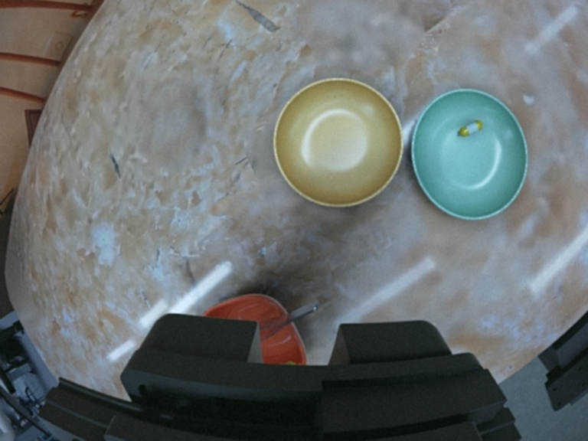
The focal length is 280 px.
The surface at <101, 10> is it farther from camera than the yellow round dish at pixel <318, 130>?

yes

What's the camera depth reading for the green round dish at pixel <489, 187>, in centimeters?

18.9 centimetres

Could you estimate how far the metal tweezers at pixel <285, 321> is from the camera, in centimeters?

20.5 centimetres

Determine the distance from the surface at <445, 249> to the surface at <227, 257>. Give it in centimeters.

19.7 centimetres

Farther one, the surface at <411, 284> or the surface at <51, 60>?

the surface at <51, 60>

